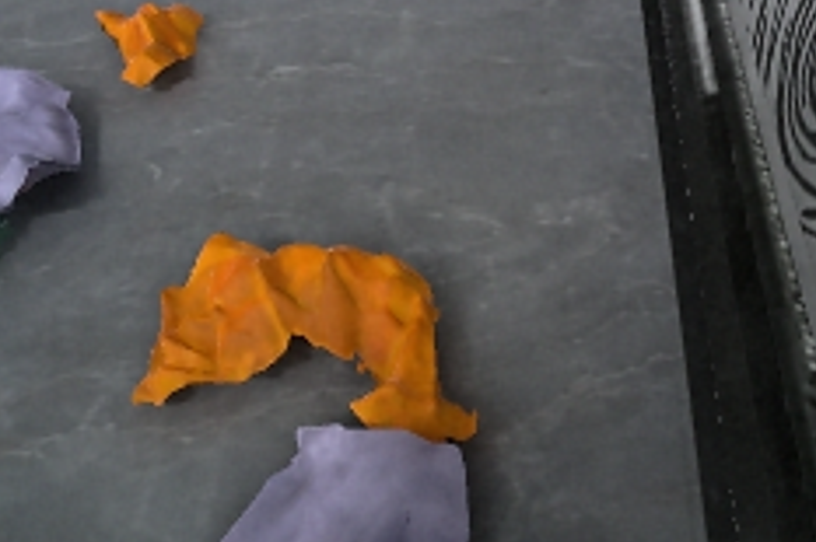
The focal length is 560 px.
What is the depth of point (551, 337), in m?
0.165
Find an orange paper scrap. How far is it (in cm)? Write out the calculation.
Location: (243, 323)
Opposite edges: (161, 314), (433, 349)
Apparent size = sqrt((433 - 161)^2 + (349 - 314)^2) = 274 px
Physical size: about 8.1 cm
Distance from the camera = focal length * physical size / apparent size = 560 * 8.1 / 274 = 16.6 cm
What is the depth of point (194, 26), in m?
0.246
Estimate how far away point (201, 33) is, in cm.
25.0
